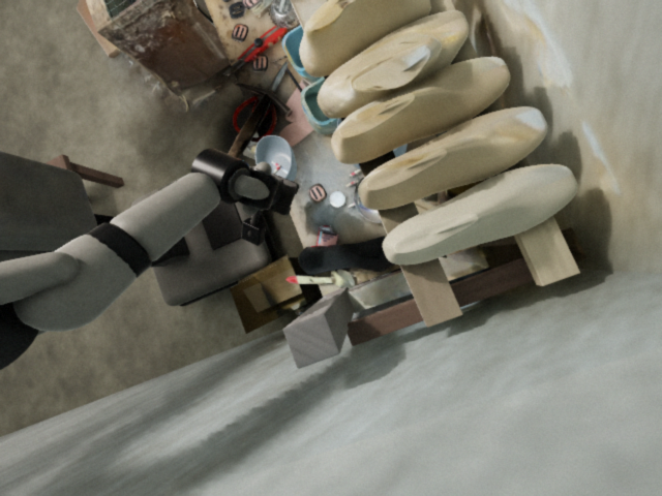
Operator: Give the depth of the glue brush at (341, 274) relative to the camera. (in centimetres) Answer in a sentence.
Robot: The depth is 66.1 cm.
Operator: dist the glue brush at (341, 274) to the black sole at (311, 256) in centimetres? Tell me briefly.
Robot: 8.1 cm or so.
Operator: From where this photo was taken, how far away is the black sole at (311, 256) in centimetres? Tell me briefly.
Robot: 66.1 cm or so.
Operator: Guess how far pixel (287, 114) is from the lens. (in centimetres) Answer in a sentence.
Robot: It's 68.5 cm away.
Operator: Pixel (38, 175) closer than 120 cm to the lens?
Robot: yes
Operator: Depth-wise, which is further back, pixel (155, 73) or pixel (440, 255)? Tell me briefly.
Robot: Pixel (155, 73), I'd say.
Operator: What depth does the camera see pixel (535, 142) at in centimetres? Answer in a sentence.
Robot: It's roughly 36.3 cm from the lens.
